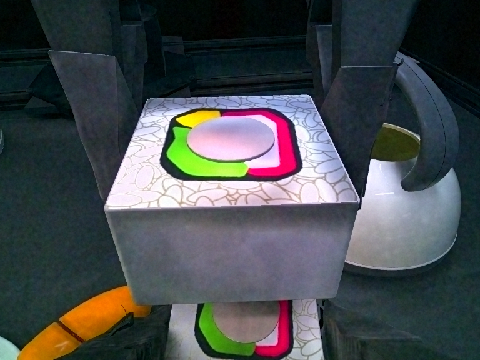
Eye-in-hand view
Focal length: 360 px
Input: What width must the gripper clear to close on the white block at pixel x=266, y=160?
Output: approx. 3.6 cm
Input: Looking at this photo, what's the depth of the white block at pixel x=266, y=160?
Output: approx. 6.0 cm
